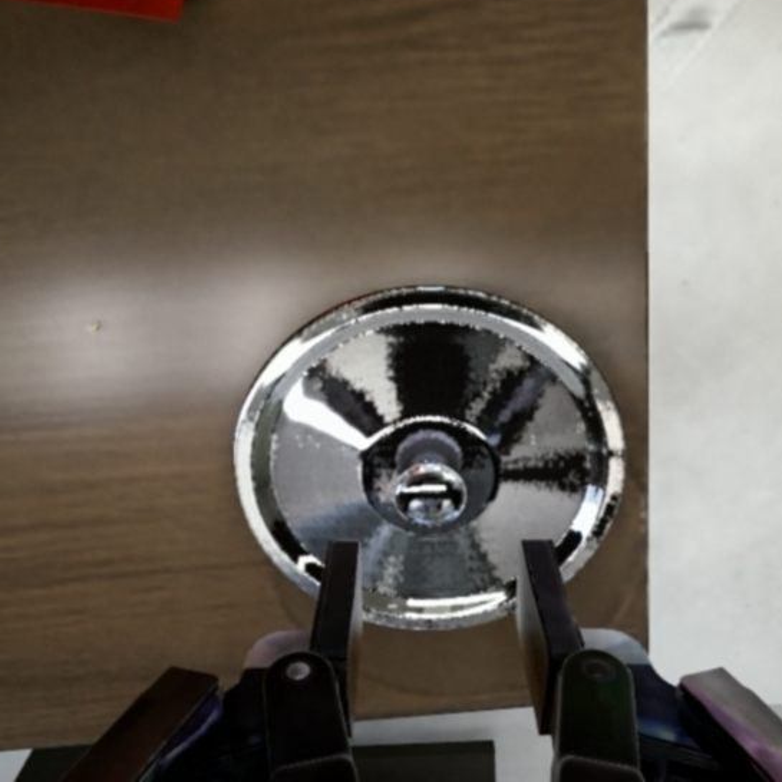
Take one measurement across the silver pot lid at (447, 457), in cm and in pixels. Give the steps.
Physical size ≈ 9.7 cm
Edge pixels: (232, 457), (627, 457)
Size in the image = 627 - 232 = 395 px
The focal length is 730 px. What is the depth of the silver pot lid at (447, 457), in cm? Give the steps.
Depth = focal length · physical size / size in the image = 730 · 9.7 / 395 = 17.9 cm
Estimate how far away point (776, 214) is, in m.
0.868
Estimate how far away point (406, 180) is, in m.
0.158
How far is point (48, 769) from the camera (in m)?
0.453
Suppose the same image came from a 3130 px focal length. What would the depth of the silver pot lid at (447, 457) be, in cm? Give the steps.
Depth = focal length · physical size / size in the image = 3130 · 9.7 / 395 = 76.9 cm
